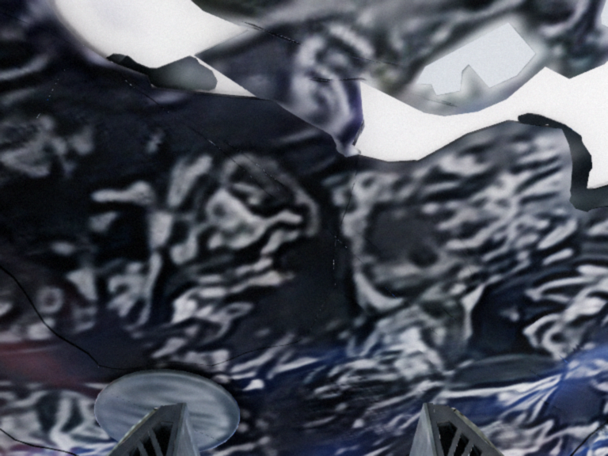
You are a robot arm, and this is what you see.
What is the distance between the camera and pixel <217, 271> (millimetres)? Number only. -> 120
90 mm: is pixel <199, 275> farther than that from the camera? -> yes
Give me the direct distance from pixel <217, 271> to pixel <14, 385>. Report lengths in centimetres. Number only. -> 7.0
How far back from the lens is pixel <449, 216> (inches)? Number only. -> 4.9
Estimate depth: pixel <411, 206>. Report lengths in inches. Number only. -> 4.9
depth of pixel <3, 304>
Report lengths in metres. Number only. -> 0.121
